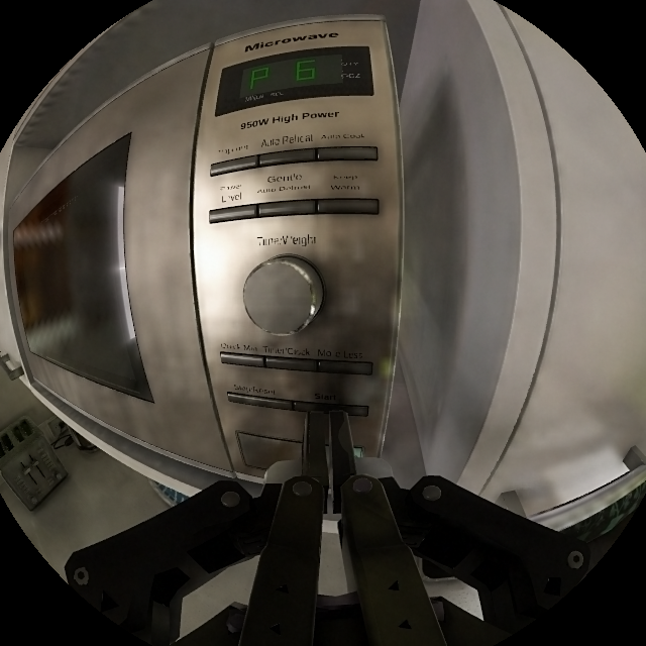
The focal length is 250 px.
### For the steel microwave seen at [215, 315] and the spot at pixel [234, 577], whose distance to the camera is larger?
The spot at pixel [234, 577].

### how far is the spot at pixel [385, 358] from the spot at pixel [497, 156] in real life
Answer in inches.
Around 3.9 inches.

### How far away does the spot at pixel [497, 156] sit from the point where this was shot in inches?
Around 2.7 inches.

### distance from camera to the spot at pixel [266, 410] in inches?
Around 4.5 inches.

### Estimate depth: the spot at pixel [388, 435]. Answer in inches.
Around 7.7 inches.

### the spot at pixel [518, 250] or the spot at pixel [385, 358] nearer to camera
The spot at pixel [518, 250].

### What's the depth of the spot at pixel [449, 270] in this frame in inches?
Around 5.7 inches.

